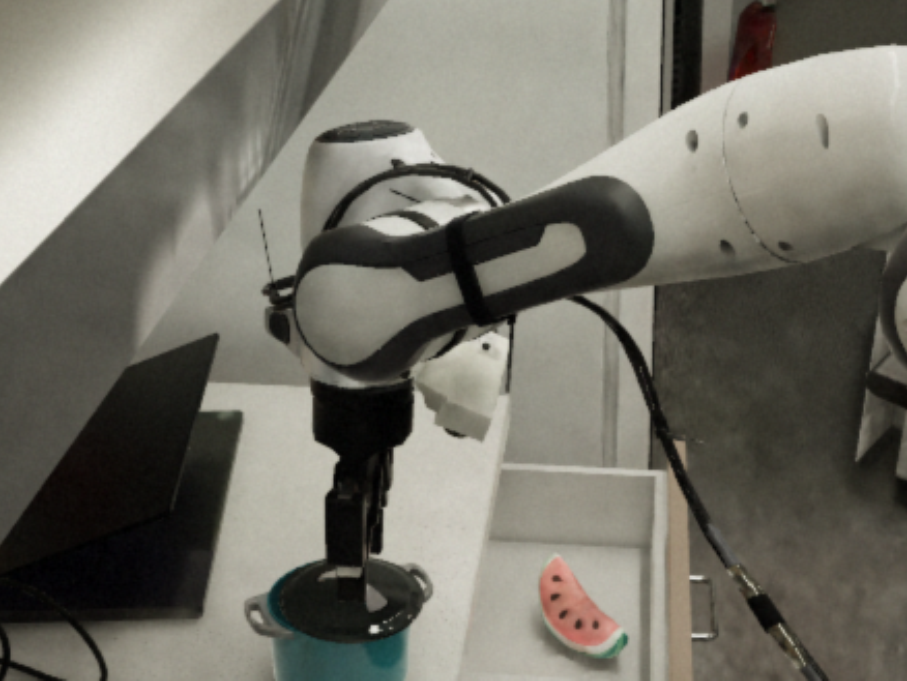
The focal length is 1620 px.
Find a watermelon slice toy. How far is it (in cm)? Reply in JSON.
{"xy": [570, 617], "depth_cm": 161.0}
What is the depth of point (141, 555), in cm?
144.6
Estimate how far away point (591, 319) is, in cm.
182.2
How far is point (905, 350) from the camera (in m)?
0.793
